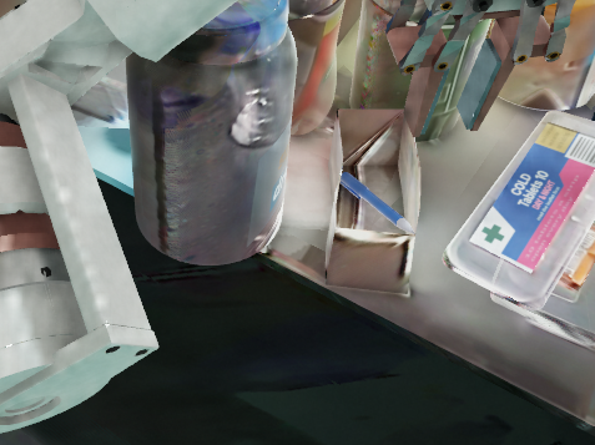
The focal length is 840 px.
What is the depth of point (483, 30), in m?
0.71
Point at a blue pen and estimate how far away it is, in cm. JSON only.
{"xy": [394, 216], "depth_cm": 63.3}
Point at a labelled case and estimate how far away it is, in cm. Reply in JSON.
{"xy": [527, 266], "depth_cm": 63.9}
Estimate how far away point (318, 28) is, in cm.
66.1
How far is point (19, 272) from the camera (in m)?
0.28
